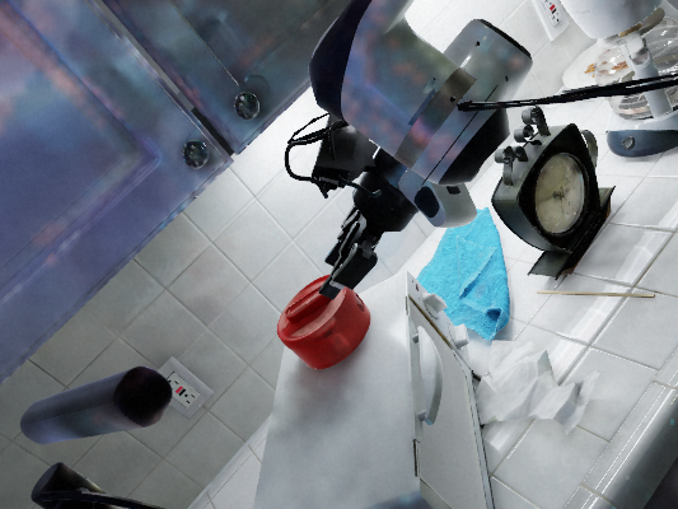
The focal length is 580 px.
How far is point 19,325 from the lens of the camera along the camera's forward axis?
60.2cm

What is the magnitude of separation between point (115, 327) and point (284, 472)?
435 mm

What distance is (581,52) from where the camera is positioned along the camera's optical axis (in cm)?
135.8

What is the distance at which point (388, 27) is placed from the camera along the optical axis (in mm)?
456

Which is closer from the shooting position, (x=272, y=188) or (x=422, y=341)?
(x=422, y=341)

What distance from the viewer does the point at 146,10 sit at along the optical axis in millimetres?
618

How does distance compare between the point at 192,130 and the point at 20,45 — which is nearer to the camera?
the point at 20,45

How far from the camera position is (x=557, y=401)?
71.5 centimetres

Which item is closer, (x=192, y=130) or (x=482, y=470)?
(x=192, y=130)

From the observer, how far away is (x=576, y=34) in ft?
4.398

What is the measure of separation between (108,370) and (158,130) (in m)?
0.497

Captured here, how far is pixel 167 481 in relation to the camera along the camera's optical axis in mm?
1039

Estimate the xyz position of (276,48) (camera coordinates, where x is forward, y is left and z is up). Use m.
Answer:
(0.696, 0.075, 0.248)

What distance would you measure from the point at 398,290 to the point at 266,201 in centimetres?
35.5

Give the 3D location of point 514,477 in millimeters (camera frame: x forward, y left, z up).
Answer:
(718, -219, -278)

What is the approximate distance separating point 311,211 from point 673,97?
64.2cm

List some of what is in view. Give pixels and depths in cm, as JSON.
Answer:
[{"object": "red round container", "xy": [314, 320], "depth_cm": 76.3}, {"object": "white crumpled paper towel", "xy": [539, 392], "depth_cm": 74.6}, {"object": "dark table clock", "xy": [528, 191], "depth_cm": 85.3}]

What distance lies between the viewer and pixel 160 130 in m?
0.638
